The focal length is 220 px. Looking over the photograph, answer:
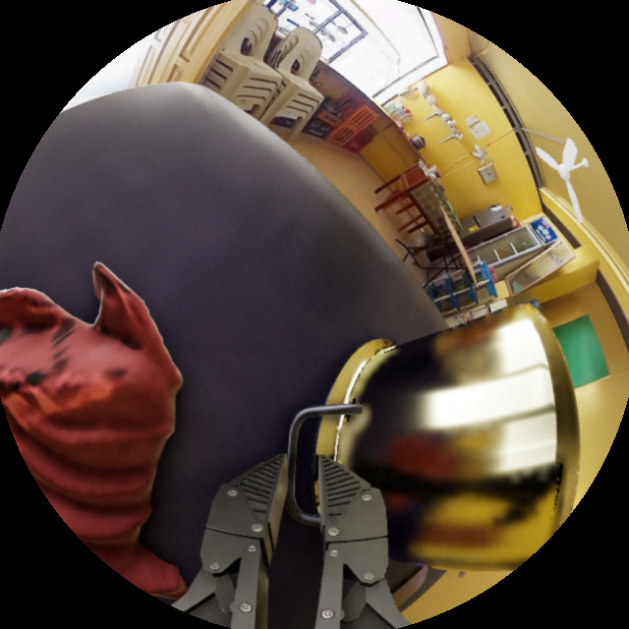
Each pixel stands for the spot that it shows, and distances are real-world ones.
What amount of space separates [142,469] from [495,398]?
18.4 centimetres

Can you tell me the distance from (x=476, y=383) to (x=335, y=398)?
10.6 cm

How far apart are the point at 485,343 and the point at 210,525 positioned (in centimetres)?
17.4

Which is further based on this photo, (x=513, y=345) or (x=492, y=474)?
(x=513, y=345)

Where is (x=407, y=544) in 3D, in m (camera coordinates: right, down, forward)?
(0.059, 0.146, 0.078)

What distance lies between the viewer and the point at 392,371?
0.160m

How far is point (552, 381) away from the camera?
0.060m

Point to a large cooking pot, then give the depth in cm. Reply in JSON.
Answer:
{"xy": [495, 381], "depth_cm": 8.9}

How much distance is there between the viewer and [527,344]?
8.5 cm

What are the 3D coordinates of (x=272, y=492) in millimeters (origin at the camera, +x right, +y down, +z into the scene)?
(-20, 87, 84)

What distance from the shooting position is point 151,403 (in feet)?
0.253

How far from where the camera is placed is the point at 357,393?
168mm

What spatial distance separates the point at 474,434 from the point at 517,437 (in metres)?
0.024

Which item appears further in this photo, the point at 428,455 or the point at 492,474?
the point at 428,455

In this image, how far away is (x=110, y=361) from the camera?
2.62 inches

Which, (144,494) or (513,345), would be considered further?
(513,345)

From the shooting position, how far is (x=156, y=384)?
82mm

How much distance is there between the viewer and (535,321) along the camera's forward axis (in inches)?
3.55
